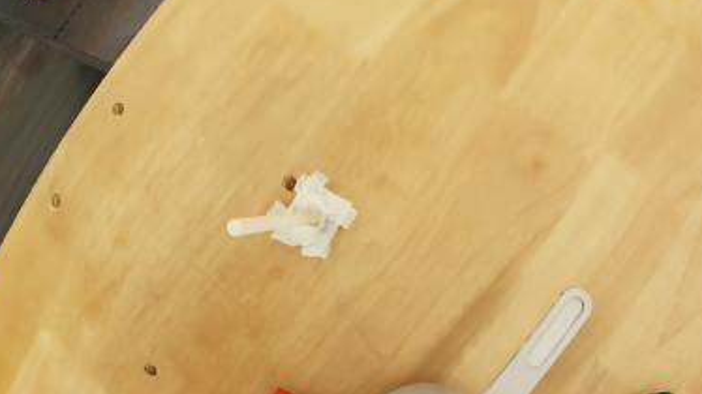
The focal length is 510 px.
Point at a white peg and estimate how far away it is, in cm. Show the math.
Location: (316, 216)
Endpoints: (279, 200), (316, 257)
Apparent span = √((316 - 279)² + (257 - 200)²) = 68 px
Actual span ≈ 4.0 cm
Distance = focal length · actual span / apparent span = 510 · 4.0 / 68 = 30.0 cm
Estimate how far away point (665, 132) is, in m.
0.31
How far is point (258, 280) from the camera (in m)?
0.29
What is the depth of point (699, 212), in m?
0.30
